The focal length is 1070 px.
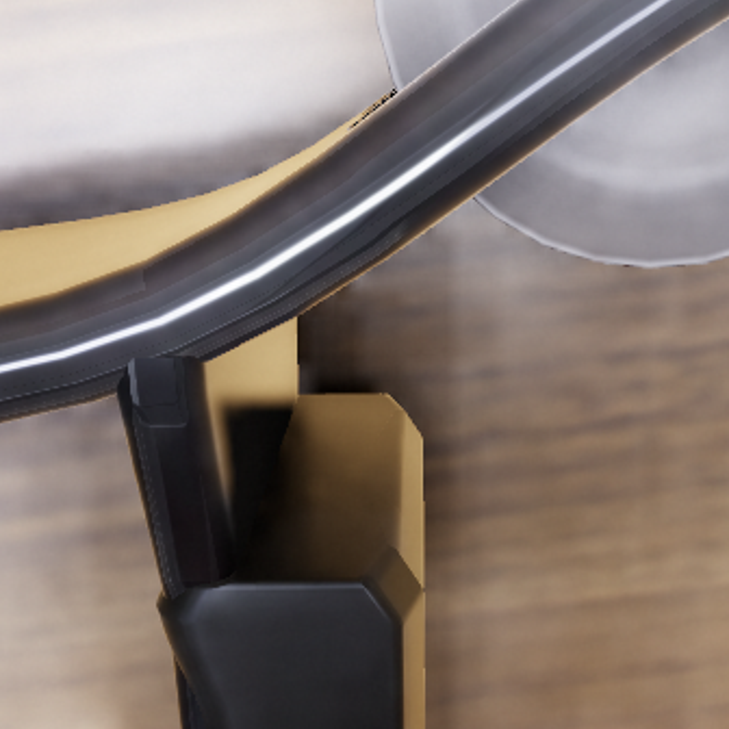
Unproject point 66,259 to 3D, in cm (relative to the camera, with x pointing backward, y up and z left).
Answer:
(-7.5, 0.7, 2.0)

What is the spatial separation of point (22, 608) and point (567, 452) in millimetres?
61

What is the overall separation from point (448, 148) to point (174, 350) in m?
0.02

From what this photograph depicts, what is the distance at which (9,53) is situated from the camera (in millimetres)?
101

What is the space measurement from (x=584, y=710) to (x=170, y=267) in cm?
8.1

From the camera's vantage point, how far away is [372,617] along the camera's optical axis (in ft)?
0.21

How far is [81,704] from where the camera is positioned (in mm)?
119

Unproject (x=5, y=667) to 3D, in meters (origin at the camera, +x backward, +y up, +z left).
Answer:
(-0.118, -0.034, 0.040)

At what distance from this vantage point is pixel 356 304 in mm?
105

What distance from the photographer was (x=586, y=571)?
4.38 inches

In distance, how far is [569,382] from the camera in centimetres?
10.6

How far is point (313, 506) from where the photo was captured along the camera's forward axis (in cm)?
7.6

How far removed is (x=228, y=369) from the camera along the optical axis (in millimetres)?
66

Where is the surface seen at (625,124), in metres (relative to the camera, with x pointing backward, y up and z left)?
(-0.069, 0.015, -0.016)

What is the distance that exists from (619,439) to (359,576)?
0.05m

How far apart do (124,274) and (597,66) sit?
0.084ft

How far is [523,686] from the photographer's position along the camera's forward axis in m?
0.12
